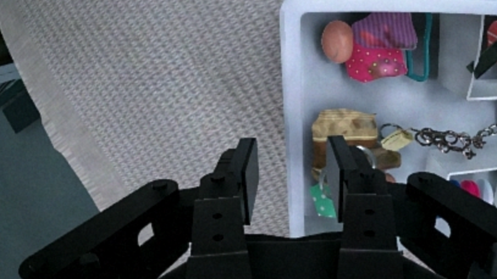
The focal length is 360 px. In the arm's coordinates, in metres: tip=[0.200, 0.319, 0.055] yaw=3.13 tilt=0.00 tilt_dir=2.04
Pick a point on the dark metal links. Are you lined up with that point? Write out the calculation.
Dark metal links: pixel (432, 134)
Where the gripper would land: (292, 148)
Error right in the picture ≈ 0.069 m
Error up in the picture ≈ 0.005 m
Picture right, in the arm's axes = (cos(yaw), sin(yaw)) = (cos(3.13), sin(3.13)) = (-1.000, 0.012)
Picture up, in the arm's axes = (-sin(yaw), cos(yaw)) = (-0.012, -1.000)
Move = error right × picture right + error up × picture up = 0.069 × (-1.000, 0.012) + 0.005 × (-0.012, -1.000) = (-0.069, -0.004) m
Goal = tip + move = (0.200, 0.319) + (-0.069, -0.004) = (0.131, 0.315) m
Length of the move = √((-0.069)² + (-0.004)²) = 0.069 m
Lined up (within 0.02 m)? 0.069 ≥ 0.02, so no
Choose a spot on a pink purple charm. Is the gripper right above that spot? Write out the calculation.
Pink purple charm: pixel (374, 39)
Where the gripper would land: (292, 148)
Error right in the picture ≈ 0.043 m
Error up in the picture ≈ 0.049 m
Picture right, in the arm's axes = (cos(yaw), sin(yaw)) = (cos(3.13), sin(3.13)) = (-1.000, 0.012)
Picture up, in the arm's axes = (-sin(yaw), cos(yaw)) = (-0.012, -1.000)
Move = error right × picture right + error up × picture up = 0.043 × (-1.000, 0.012) + 0.049 × (-0.012, -1.000) = (-0.044, -0.048) m
Goal = tip + move = (0.200, 0.319) + (-0.044, -0.048) = (0.156, 0.271) m
Length of the move = √((-0.044)² + (-0.048)²) = 0.065 m
Lined up (within 0.02 m)? 0.065 ≥ 0.02, so no
